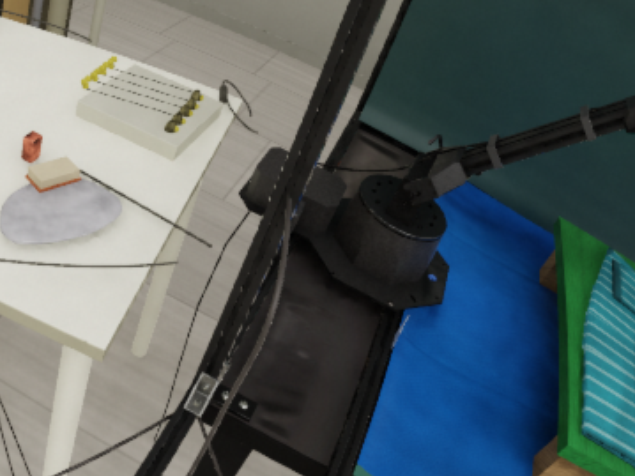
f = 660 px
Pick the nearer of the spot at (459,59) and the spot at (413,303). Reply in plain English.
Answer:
Pretty sure it's the spot at (413,303).
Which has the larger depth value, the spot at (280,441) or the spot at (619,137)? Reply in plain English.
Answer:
The spot at (619,137), it's more distant.
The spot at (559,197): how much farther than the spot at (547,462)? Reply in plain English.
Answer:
The spot at (559,197) is 46.8 cm farther back.
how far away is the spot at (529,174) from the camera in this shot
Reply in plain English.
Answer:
It's roughly 117.7 cm from the lens.
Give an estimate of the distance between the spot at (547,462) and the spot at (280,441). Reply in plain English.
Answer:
My estimate is 32.4 cm.
